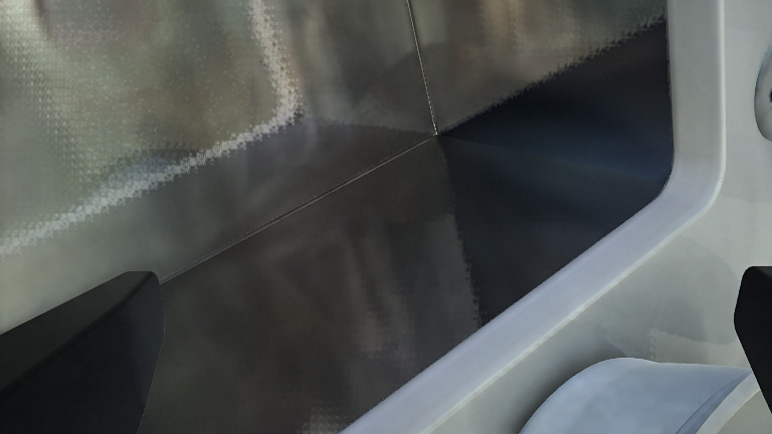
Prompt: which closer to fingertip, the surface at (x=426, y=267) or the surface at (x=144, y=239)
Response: the surface at (x=426, y=267)

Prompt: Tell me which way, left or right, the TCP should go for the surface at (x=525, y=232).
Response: right

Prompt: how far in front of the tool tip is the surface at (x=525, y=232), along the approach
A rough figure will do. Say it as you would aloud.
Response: seventeen centimetres

